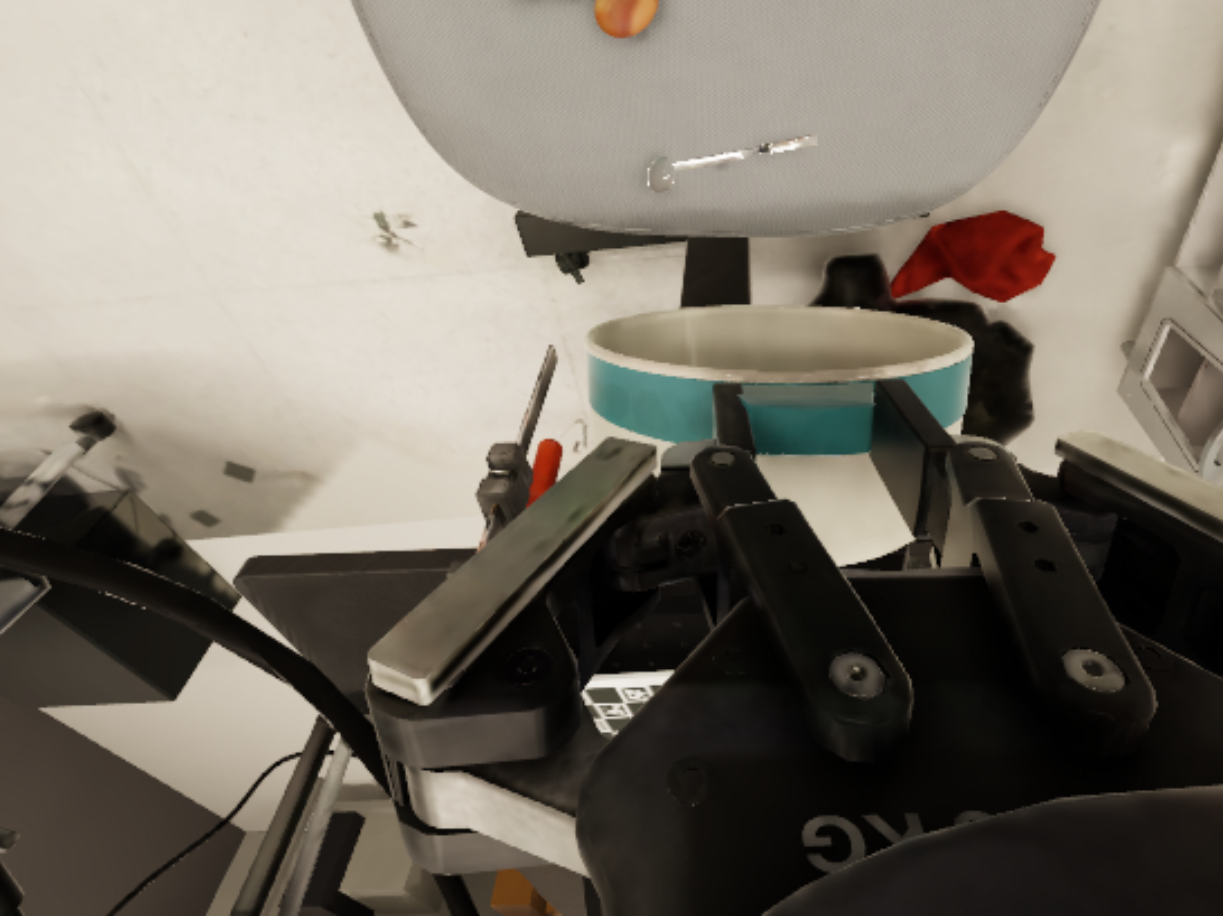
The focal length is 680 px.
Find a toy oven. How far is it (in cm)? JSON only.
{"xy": [1212, 379], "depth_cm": 96.5}
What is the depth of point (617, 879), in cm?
6.1
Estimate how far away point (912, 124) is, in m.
0.461
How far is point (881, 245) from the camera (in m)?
1.133
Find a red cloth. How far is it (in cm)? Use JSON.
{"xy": [986, 263], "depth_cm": 110.1}
